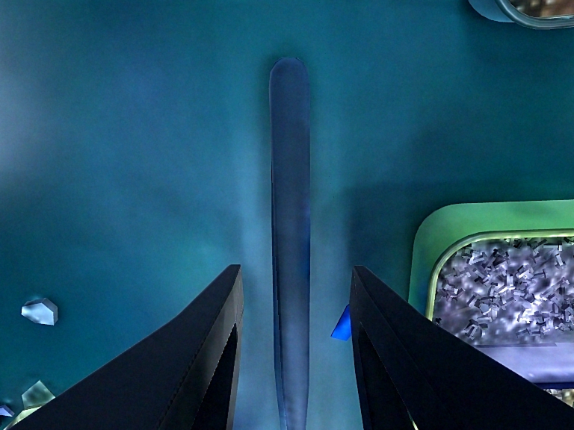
The small pale scrap @ x=36, y=311 — depth? (Unit: centimeters) About 12.2 centimetres.
How much deeper does pixel x=486, y=351 sit in the image than pixel x=63, y=110? (Unit: centimeters) Close to 2.2 centimetres.
Which one is deeper in the image, pixel x=180, y=272 or pixel x=215, y=316? Pixel x=180, y=272, by depth.
5.9 centimetres — is pixel x=277, y=141 closer than that to the camera? No.
So how far away from us is pixel x=161, y=149 in this picture? (Unit: centimeters) Its depth is about 10.5 centimetres.
Checking: how far is pixel x=5, y=116 from my camera right now? (Unit: centimeters) Estimated at 10.2 centimetres.
